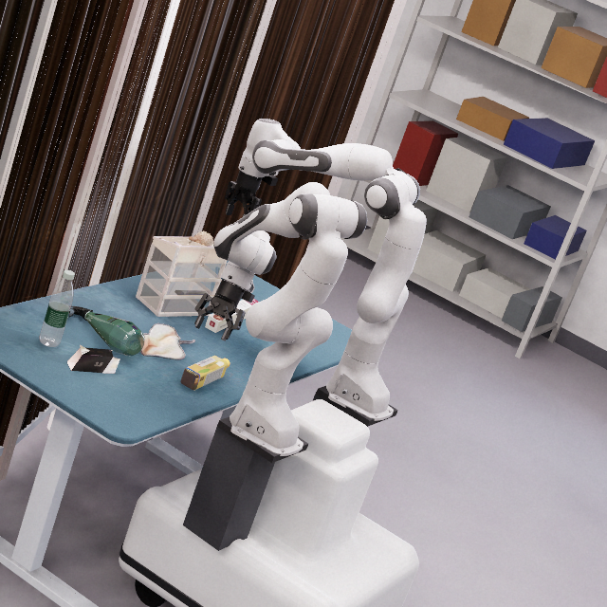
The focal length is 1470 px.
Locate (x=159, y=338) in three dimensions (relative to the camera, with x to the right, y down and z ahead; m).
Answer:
(-0.442, 0.106, 4.513)

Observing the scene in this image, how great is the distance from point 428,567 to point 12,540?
1.53m

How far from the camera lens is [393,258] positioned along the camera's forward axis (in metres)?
4.34

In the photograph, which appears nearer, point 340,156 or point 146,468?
point 340,156

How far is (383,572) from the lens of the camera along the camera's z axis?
4398mm

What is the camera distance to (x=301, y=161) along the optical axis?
439.4cm

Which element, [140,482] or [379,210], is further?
[140,482]

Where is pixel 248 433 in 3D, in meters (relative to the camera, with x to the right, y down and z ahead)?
(-0.152, 0.362, 4.081)

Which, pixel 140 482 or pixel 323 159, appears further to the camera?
pixel 140 482

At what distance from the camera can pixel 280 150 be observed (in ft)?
14.49

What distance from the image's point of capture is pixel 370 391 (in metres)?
4.46

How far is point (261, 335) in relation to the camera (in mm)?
3959

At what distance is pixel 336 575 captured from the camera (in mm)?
4294

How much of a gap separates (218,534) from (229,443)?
0.28 meters

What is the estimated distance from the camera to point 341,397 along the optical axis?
4.49 meters

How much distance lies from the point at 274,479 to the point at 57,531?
0.83 meters

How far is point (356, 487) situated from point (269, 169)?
98.7 cm
